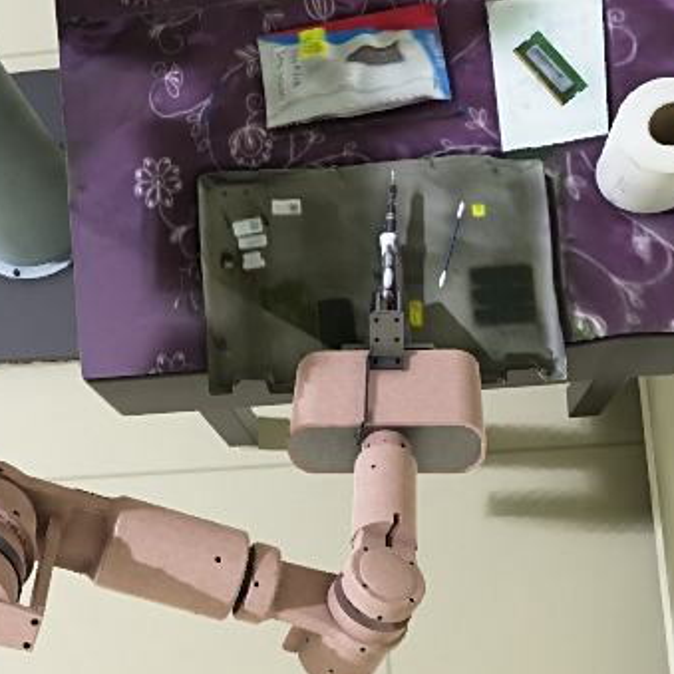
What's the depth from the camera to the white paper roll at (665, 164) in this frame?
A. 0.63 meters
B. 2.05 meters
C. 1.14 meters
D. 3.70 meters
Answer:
C
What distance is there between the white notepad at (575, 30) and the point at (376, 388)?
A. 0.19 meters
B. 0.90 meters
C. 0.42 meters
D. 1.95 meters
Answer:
C
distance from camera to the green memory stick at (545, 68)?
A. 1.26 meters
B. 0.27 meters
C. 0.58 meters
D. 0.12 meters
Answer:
A
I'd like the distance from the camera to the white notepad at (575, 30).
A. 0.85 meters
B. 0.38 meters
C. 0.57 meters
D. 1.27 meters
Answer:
D
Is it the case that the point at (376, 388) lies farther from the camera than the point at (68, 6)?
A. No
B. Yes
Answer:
A
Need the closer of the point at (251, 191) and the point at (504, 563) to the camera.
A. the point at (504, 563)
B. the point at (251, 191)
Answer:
B
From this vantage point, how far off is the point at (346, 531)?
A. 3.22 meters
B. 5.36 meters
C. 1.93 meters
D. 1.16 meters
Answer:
C
